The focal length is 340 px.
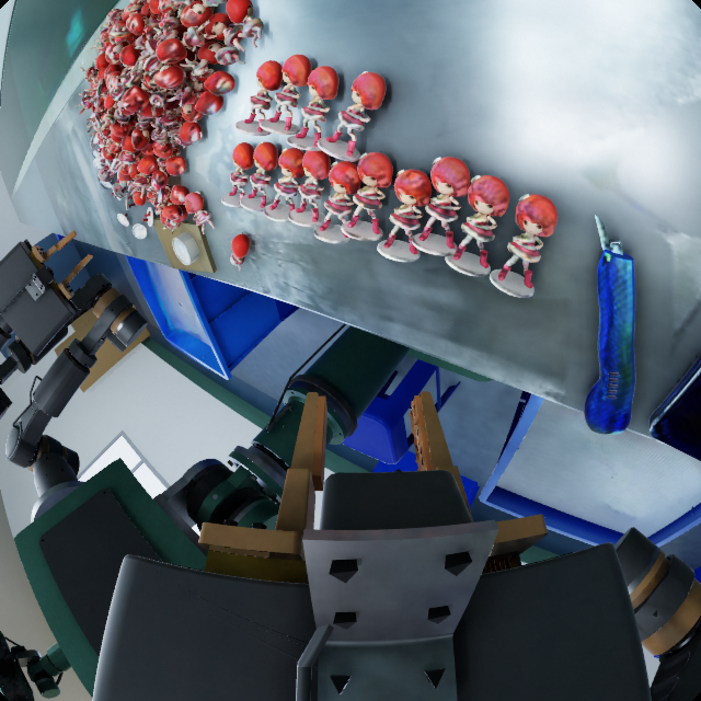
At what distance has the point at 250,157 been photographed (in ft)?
0.670

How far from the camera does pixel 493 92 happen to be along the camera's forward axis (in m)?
0.113

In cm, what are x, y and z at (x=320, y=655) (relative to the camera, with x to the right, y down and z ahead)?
(-0.6, 6.0, 4.7)

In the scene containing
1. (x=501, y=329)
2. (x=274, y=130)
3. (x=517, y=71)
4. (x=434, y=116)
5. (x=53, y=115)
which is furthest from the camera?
(x=53, y=115)

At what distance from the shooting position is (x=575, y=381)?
7.26 inches

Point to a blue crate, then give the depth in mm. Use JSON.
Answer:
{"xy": [220, 305], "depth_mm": 958}

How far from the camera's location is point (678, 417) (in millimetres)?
133

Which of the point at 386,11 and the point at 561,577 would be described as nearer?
the point at 561,577

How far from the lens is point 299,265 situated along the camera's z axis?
26.8cm

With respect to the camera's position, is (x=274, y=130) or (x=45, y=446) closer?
(x=274, y=130)

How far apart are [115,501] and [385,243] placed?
469mm

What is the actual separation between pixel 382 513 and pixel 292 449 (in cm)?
47.3

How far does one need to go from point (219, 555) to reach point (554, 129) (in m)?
0.199

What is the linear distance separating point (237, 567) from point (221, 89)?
0.261 m

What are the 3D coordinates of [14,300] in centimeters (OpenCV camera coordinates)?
(-45.8, -6.8, 29.3)

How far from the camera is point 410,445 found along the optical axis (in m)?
1.101

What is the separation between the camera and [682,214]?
0.298ft

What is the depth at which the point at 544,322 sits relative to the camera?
175 millimetres
